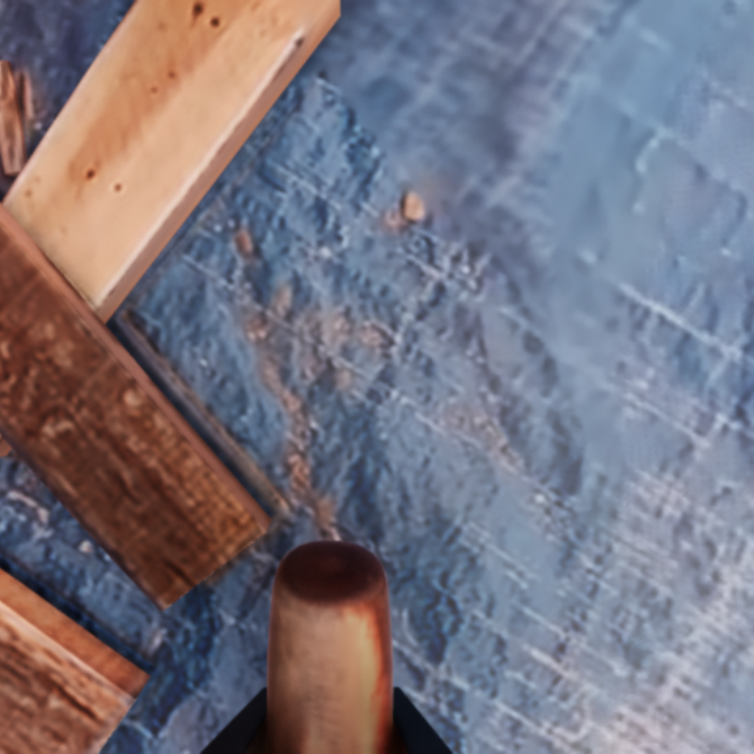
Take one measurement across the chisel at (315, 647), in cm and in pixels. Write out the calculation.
Physical size ≈ 3.1 cm
Edge pixels: (268, 647), (392, 647)
Size in pixels = 392 − 268 = 124 px
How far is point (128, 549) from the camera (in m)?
0.135
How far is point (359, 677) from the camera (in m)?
0.088
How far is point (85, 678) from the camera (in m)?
0.146
